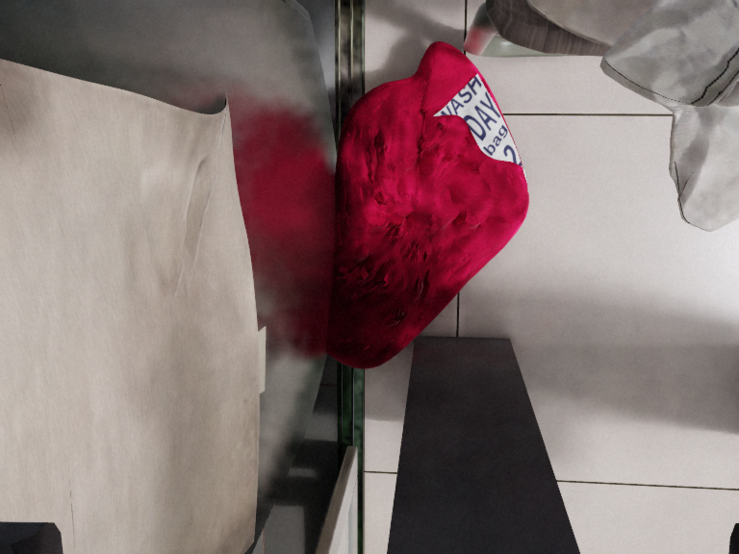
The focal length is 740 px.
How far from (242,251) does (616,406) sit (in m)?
0.765

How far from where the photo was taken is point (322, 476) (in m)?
1.173

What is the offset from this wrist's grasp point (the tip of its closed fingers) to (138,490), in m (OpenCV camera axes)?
(-0.112, 0.065, 0.260)

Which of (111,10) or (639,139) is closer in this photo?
(111,10)

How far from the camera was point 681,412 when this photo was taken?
1098mm

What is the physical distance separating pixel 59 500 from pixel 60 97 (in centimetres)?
15.5

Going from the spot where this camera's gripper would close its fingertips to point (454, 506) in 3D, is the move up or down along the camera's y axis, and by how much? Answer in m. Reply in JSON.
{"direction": "down", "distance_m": 0.152}

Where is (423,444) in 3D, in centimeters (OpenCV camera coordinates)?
(5.3, 16.4, 72.6)

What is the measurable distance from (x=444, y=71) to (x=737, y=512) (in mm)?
788

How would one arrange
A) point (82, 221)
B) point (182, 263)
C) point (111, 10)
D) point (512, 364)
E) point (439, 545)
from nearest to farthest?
point (82, 221) → point (111, 10) → point (182, 263) → point (439, 545) → point (512, 364)

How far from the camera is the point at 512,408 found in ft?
2.697

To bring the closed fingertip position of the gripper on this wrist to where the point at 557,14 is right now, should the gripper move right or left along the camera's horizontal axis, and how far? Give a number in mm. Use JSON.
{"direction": "right", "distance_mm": 149}

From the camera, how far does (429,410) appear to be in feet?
2.677

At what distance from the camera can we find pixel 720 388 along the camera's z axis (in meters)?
1.086

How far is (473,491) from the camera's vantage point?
632mm

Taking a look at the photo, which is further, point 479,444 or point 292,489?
point 292,489

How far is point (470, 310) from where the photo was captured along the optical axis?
1099 mm

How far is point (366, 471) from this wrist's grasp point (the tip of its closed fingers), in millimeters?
1110

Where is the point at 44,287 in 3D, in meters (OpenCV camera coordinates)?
(-0.119, 0.004, 0.271)

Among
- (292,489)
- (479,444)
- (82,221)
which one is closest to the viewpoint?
(82,221)

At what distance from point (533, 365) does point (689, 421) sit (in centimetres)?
24.4

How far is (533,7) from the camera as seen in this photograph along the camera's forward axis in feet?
2.025

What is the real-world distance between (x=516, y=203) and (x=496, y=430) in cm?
33.3

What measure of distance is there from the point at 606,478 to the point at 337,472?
16.26 inches

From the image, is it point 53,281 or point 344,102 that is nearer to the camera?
point 53,281

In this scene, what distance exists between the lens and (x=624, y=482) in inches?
44.40

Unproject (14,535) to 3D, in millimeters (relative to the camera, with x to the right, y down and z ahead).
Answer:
(-39, 28, 81)
